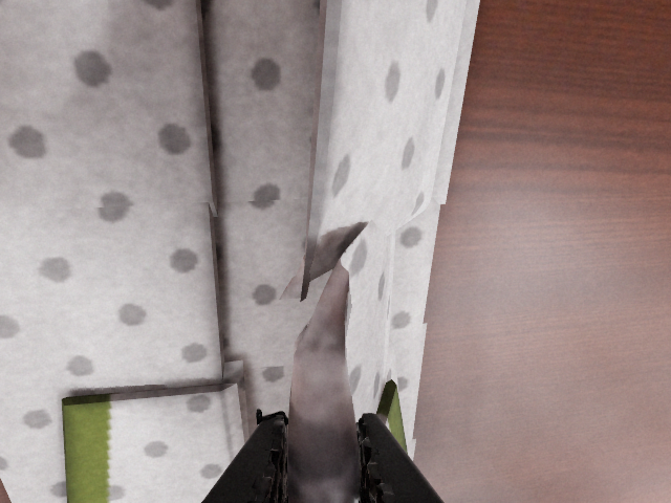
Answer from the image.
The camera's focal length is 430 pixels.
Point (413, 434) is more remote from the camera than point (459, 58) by 7.8 cm.
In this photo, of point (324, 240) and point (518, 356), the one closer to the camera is point (324, 240).
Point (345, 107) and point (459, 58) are 7.5 cm apart.
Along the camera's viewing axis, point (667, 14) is 15.5 cm out.
